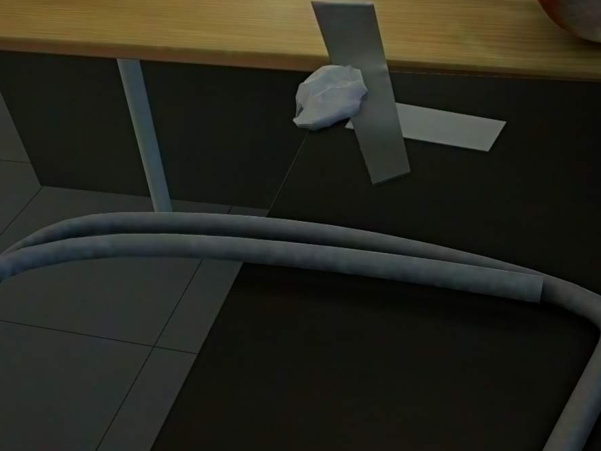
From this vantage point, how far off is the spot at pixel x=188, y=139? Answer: That's 1.88 m.
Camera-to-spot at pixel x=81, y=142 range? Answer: The camera is 2.00 m from the spot at pixel x=81, y=142.
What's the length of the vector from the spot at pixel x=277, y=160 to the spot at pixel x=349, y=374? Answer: Just about 1.66 m.
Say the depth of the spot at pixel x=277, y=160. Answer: Close to 1.84 m.
